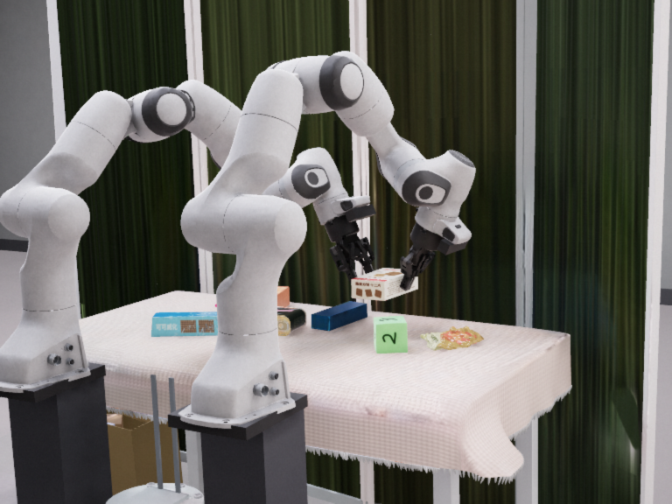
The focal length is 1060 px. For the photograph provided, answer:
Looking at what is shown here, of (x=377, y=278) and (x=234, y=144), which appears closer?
(x=234, y=144)

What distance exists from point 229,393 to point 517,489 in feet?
3.147

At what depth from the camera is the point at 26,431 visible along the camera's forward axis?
220.5cm

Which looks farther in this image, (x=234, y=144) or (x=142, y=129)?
(x=142, y=129)

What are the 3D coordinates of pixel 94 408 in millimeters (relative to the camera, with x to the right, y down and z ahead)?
(-510, 329, 2241)

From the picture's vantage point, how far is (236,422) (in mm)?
1842

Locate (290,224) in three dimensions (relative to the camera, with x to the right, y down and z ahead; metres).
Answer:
(-0.080, -0.048, 1.840)

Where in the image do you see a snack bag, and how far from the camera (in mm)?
(459, 340), 2366 mm

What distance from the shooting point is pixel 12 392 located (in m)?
2.099

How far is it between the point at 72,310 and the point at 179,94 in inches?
19.84

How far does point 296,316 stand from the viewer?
2.540 metres

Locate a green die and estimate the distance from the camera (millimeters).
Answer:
[388, 339], 2329 millimeters

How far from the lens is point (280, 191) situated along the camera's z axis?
2480 millimetres

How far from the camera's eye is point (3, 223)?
7.218ft

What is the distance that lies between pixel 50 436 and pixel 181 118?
70.9cm

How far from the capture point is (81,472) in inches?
87.42

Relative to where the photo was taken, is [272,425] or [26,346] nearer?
[272,425]

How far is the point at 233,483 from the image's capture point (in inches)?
76.78

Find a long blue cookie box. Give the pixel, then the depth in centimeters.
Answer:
[185,320], 253.4 centimeters

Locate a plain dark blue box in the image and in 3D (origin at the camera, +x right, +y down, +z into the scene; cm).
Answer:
(332, 320), at (-0.7, 16.5, 255.1)

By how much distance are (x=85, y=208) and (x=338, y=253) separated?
64.2 centimetres
